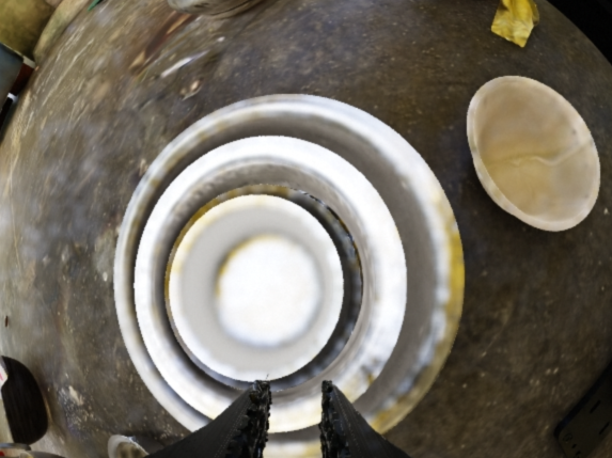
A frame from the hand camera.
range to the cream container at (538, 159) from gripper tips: 0.242 meters
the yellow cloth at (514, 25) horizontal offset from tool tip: 0.237 meters right
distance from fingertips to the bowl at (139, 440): 0.265 meters
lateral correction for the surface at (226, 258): 0.054 meters left
